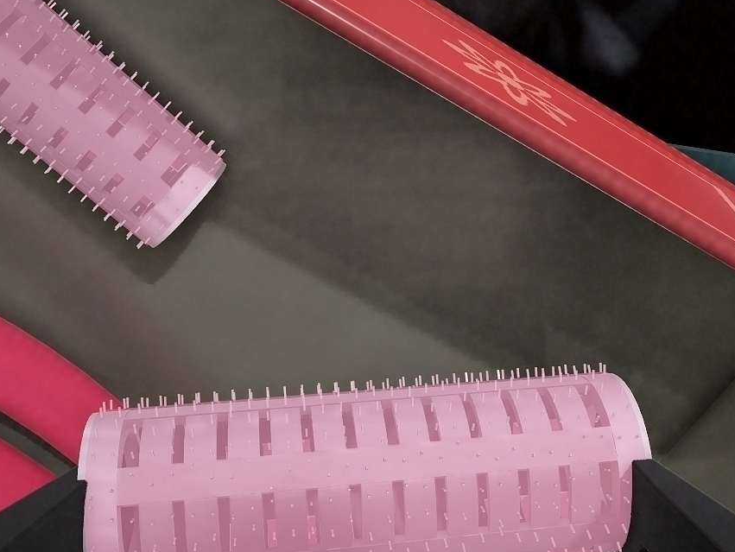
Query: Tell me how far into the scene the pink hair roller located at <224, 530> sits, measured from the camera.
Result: Depth: 0.118 m.
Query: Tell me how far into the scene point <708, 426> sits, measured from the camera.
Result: Depth: 0.187 m.
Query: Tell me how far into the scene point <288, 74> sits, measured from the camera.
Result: Depth: 0.163 m.
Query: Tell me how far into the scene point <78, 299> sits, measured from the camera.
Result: Depth: 0.186 m.
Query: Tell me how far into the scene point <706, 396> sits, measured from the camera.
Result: Depth: 0.190 m.
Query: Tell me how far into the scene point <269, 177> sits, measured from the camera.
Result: Depth: 0.172 m.
